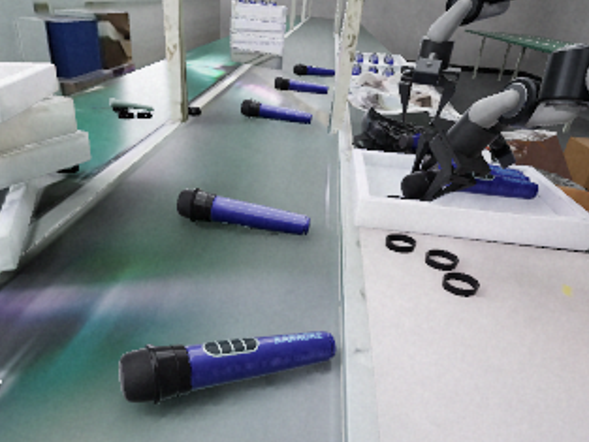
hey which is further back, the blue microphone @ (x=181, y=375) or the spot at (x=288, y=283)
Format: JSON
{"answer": "spot at (x=288, y=283)"}

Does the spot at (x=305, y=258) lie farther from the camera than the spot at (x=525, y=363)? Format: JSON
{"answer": true}

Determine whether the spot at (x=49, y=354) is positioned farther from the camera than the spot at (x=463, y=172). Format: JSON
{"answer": false}

